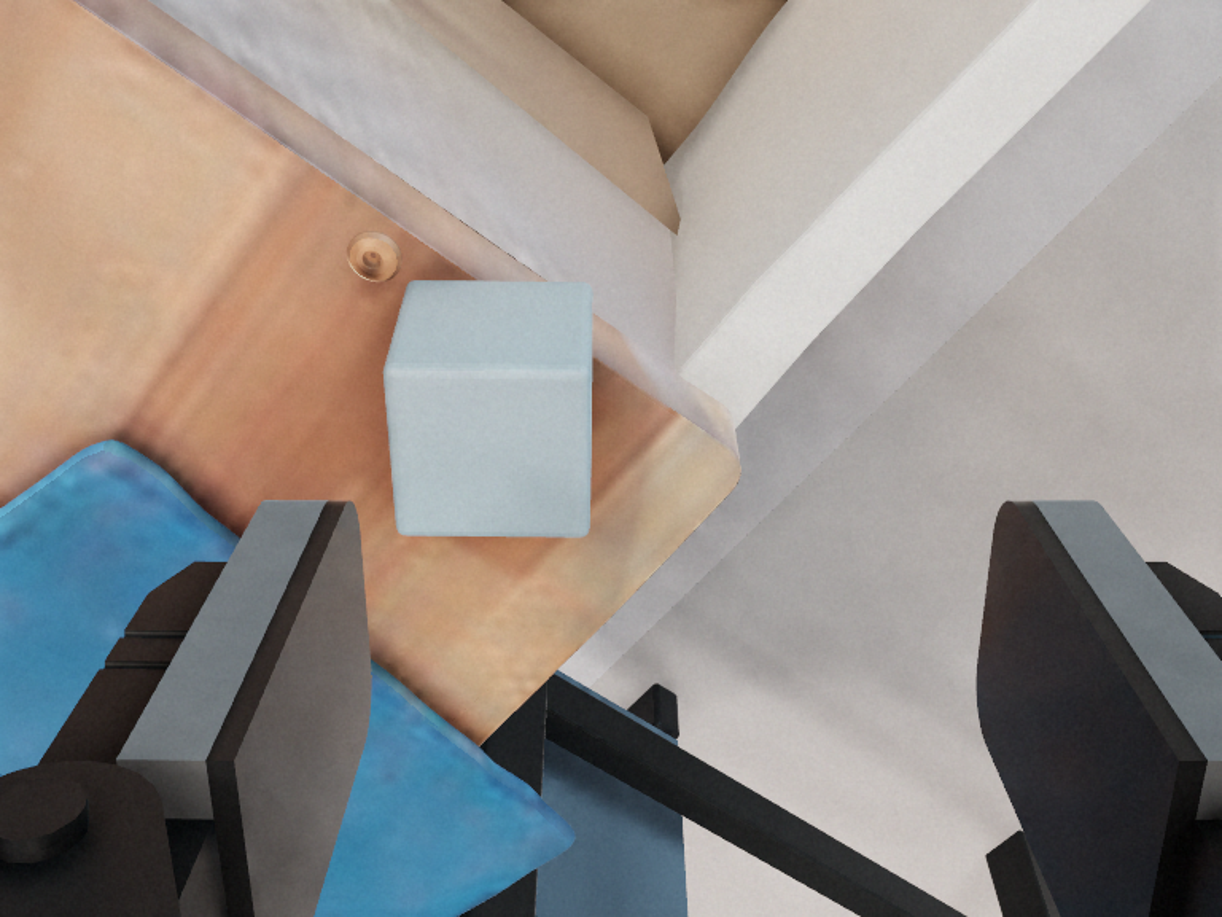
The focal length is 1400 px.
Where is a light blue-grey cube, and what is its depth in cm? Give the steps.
Location: (495, 430)
Edges: (486, 536), (488, 281)
Apparent span = sqrt((488 - 486)^2 + (536 - 281)^2) = 255 px
Real span ≈ 3.2 cm
Distance from the camera = focal length * real span / apparent span = 1400 * 3.2 / 255 = 17.6 cm
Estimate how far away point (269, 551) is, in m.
0.101
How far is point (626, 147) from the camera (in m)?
0.254
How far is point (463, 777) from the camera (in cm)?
22.3
